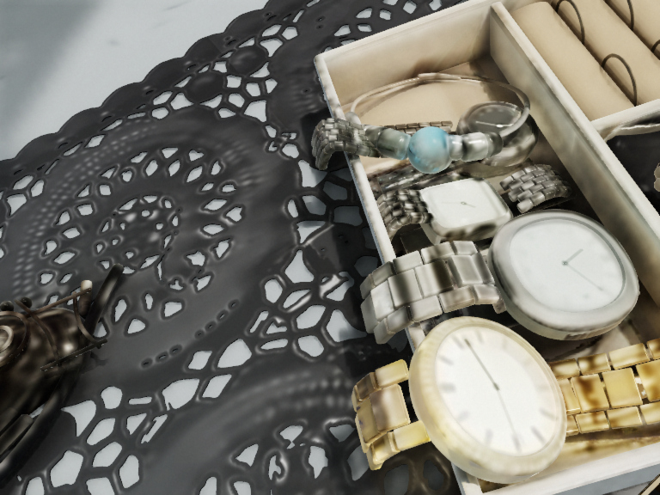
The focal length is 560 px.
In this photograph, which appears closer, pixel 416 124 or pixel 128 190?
pixel 416 124

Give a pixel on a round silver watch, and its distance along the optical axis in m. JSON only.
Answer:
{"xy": [543, 249], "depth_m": 0.145}

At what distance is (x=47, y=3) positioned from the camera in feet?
1.092

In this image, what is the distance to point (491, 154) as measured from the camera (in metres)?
0.163

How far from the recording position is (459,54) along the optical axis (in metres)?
0.210

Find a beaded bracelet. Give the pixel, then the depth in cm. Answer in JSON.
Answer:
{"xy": [425, 153], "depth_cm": 16.0}

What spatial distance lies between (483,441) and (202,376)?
3.72 inches

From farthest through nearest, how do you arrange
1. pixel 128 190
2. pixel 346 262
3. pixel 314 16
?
pixel 314 16 → pixel 128 190 → pixel 346 262

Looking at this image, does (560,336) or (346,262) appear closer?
(560,336)

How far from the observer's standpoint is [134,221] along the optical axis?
0.216 m

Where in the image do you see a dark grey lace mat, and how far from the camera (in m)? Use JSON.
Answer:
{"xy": [267, 382], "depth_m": 0.167}

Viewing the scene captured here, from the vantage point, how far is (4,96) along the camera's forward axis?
0.949ft

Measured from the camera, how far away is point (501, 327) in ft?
0.423

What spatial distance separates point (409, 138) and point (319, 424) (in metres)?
0.086

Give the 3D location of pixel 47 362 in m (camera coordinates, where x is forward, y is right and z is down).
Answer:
(0.179, -0.091, 0.037)

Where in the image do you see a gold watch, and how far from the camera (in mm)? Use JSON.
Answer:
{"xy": [500, 413], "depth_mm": 115}

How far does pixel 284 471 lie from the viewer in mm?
152

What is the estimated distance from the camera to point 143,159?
0.234 m

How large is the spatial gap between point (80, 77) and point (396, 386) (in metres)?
0.243

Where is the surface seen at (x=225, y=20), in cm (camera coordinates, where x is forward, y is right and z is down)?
(27.7, -5.2, -11.3)

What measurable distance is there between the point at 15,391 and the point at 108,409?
0.102 ft
